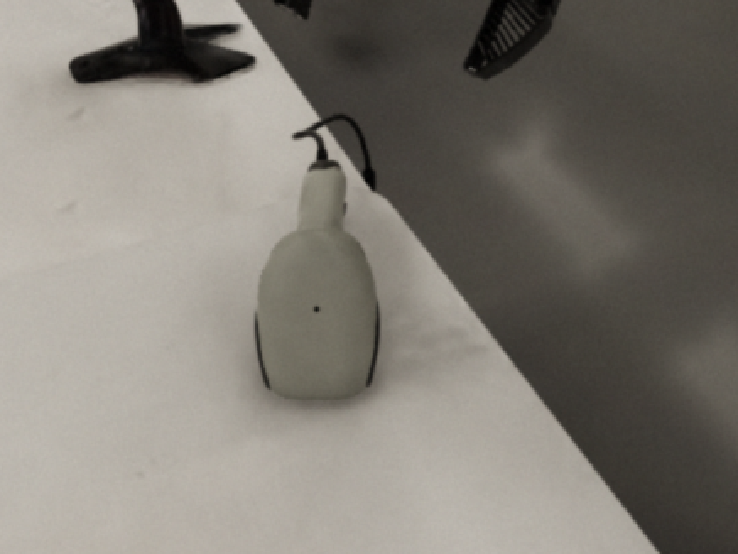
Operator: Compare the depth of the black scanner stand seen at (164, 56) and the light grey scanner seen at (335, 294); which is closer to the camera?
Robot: The light grey scanner
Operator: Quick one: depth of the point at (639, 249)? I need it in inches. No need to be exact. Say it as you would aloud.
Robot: Sixty-three inches
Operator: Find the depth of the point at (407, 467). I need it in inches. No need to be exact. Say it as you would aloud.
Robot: Fifteen inches
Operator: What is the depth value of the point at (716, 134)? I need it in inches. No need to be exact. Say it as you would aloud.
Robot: Seventy-five inches
